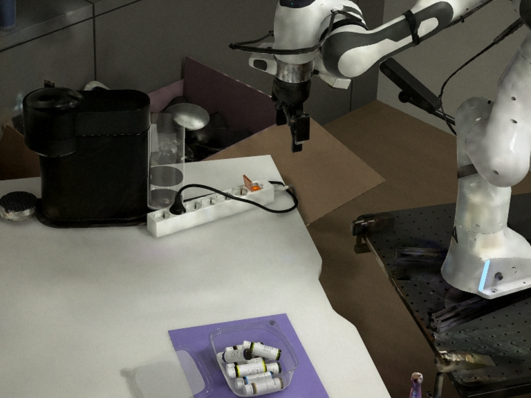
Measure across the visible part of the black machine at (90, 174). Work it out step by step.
Real size ≈ 32.2 cm
Edges: (85, 90), (94, 227)
Size in pixels = sqrt((94 - 85)^2 + (227 - 90)^2) = 137 px
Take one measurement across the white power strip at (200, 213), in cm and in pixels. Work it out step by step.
Real size ≈ 5.9 cm
Edges: (196, 199), (204, 223)
Size in pixels = sqrt((204 - 196)^2 + (223 - 199)^2) = 25 px
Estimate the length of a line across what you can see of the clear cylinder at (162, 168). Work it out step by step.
Real size ≈ 8.5 cm
Edges: (147, 168), (184, 168)
Size in pixels = 184 - 147 = 37 px
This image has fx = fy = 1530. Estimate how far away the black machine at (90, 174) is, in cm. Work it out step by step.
Depth = focal length * real size / size in pixels = 1530 * 32.2 / 137 = 359.6 cm
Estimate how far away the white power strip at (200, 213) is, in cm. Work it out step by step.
Depth = focal length * real size / size in pixels = 1530 * 5.9 / 25 = 361.1 cm
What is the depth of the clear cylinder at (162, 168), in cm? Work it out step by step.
Depth = focal length * real size / size in pixels = 1530 * 8.5 / 37 = 351.5 cm
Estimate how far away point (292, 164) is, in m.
4.33
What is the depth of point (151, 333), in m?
3.20
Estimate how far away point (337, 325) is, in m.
3.25
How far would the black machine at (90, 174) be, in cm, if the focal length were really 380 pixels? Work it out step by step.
Depth = focal length * real size / size in pixels = 380 * 32.2 / 137 = 89.3 cm
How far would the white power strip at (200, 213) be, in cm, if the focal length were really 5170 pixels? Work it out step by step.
Depth = focal length * real size / size in pixels = 5170 * 5.9 / 25 = 1220.1 cm
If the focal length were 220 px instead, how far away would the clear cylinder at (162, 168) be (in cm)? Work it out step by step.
Depth = focal length * real size / size in pixels = 220 * 8.5 / 37 = 50.5 cm
